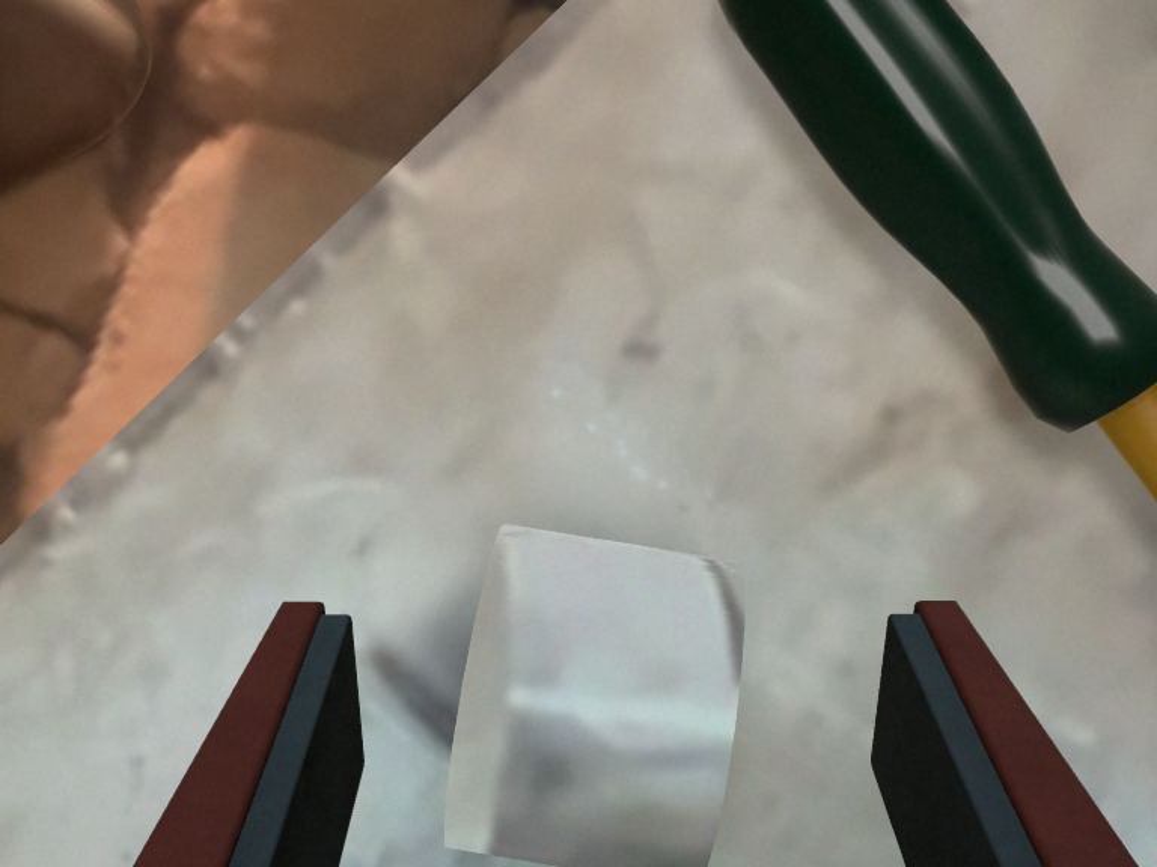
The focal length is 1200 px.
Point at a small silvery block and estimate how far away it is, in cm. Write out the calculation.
Position in the image: (561, 637)
Edge pixels: (462, 684), (734, 728)
Apparent size = sqrt((734 - 462)^2 + (728 - 684)^2) = 276 px
Real size ≈ 3.4 cm
Depth = focal length * real size / apparent size = 1200 * 3.4 / 276 = 14.8 cm
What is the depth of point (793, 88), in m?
0.190
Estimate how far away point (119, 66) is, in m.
0.547
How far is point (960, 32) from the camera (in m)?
0.180
